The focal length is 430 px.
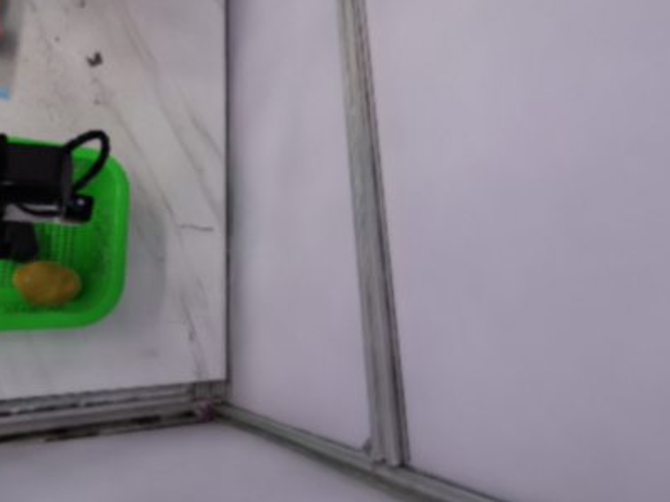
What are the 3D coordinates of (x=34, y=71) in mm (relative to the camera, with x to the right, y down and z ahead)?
(-522, -310, 607)

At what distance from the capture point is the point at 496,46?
1.415ft

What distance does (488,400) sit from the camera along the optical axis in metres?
0.44

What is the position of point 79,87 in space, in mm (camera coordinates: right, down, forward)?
(-464, -295, 656)

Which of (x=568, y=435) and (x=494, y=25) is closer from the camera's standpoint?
(x=568, y=435)

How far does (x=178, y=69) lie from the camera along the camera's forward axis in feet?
2.59

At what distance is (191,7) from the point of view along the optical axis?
826 mm

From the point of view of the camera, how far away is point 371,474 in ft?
1.71

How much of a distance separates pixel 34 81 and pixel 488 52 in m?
0.69

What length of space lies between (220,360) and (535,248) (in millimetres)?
571

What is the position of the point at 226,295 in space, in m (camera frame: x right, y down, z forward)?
(-0.223, 0.079, 0.830)

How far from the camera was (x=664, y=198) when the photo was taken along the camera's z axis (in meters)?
0.34

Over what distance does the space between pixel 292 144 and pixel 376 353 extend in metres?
0.37

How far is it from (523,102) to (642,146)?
0.10 metres

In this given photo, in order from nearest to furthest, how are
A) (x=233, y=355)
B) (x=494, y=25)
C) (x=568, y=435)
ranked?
(x=568, y=435) < (x=494, y=25) < (x=233, y=355)

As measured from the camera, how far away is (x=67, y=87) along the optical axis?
2.108ft

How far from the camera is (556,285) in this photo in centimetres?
39.6

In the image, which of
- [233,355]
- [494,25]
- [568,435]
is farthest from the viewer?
[233,355]

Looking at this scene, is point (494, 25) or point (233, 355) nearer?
point (494, 25)

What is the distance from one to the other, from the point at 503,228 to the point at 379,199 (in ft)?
0.50

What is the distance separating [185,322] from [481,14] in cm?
63.5

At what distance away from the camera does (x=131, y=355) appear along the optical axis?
0.68m
